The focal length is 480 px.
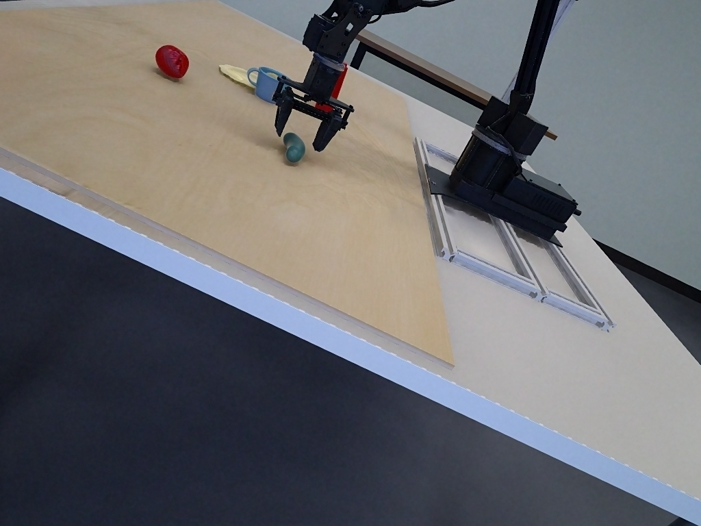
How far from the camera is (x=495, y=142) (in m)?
0.72

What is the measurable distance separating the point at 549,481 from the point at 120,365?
1.27m

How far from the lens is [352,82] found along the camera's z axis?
128.4 centimetres

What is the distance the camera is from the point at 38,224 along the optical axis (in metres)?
1.42

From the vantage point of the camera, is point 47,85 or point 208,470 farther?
point 208,470

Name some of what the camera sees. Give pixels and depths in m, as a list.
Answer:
- teal cucumber (296,148): 0.584 m
- red strawberry (173,55): 0.648 m

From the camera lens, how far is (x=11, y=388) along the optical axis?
38.78 inches

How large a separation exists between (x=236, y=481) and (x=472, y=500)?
639 millimetres

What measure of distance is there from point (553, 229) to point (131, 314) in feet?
3.51

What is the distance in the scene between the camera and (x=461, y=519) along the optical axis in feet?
3.95

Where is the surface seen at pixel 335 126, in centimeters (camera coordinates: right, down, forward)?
(-1.8, -17.0, 59.6)

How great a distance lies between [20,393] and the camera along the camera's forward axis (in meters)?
0.98

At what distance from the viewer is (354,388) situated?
1.43 meters

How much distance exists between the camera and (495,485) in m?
1.35

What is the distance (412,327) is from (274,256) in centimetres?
13.2

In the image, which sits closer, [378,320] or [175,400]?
[378,320]

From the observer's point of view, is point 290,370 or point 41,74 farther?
point 290,370

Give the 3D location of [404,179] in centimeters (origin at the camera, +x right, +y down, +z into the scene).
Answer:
(8.5, -13.3, 75.7)
